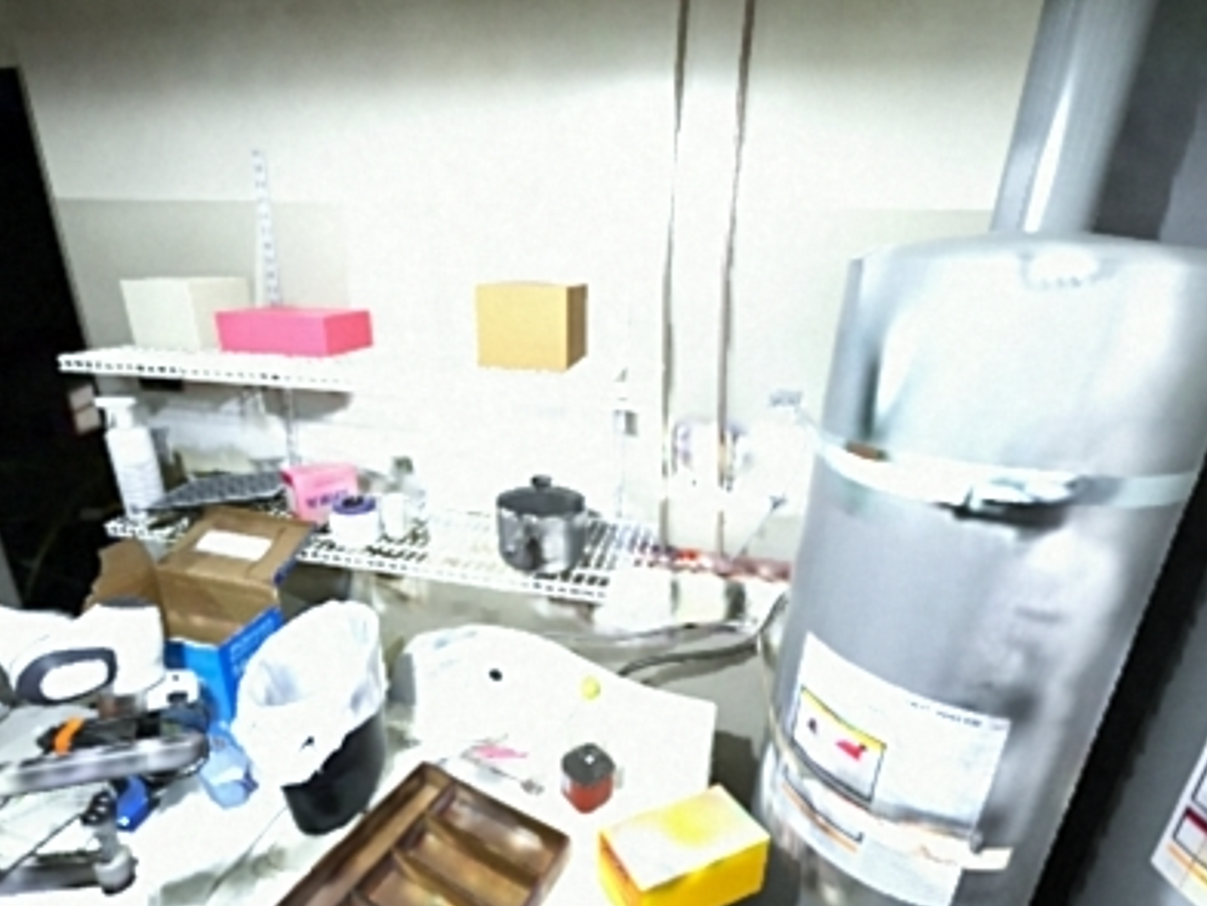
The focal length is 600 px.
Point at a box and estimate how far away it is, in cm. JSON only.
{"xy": [534, 337], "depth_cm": 112.0}
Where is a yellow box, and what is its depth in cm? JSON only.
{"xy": [657, 861], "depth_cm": 82.6}
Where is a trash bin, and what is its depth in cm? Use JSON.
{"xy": [287, 694], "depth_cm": 104.2}
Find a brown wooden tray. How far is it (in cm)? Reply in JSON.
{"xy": [426, 882], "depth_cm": 87.3}
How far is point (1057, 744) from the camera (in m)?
0.823
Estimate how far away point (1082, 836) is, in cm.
140.3
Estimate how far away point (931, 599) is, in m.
0.799
